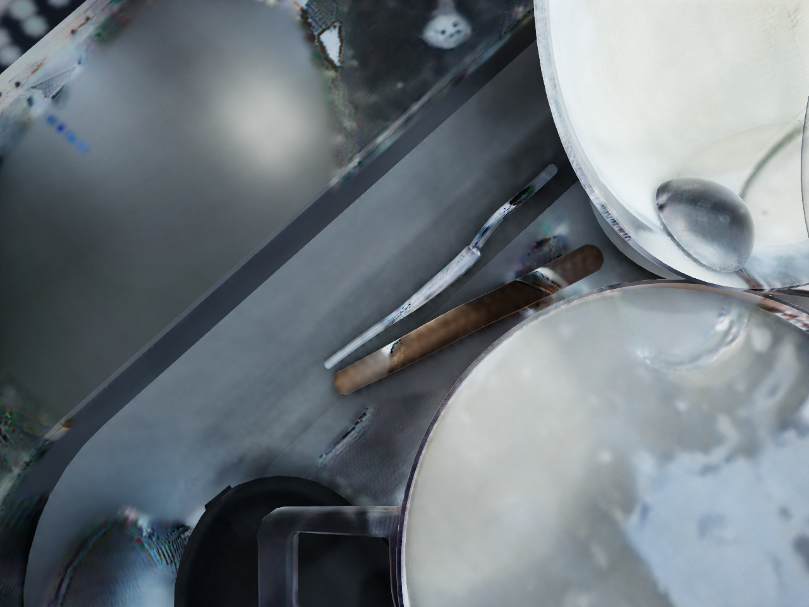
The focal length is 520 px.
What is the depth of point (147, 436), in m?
0.232
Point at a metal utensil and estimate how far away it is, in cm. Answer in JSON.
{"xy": [452, 270], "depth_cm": 30.7}
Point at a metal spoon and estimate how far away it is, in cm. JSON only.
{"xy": [695, 218], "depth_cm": 18.7}
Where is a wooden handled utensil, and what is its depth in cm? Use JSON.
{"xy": [415, 345], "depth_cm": 29.5}
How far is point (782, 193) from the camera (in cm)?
21.3
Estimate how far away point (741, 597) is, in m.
0.190
